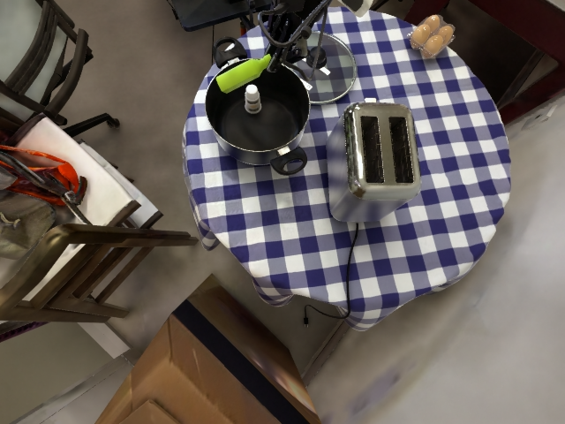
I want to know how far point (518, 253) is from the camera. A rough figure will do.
Depth: 66 cm.
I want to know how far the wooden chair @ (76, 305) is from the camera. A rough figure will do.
Depth: 78 cm.
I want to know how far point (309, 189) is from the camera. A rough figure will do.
Depth: 65 cm.
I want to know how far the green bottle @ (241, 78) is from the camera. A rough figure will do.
Depth: 49 cm.
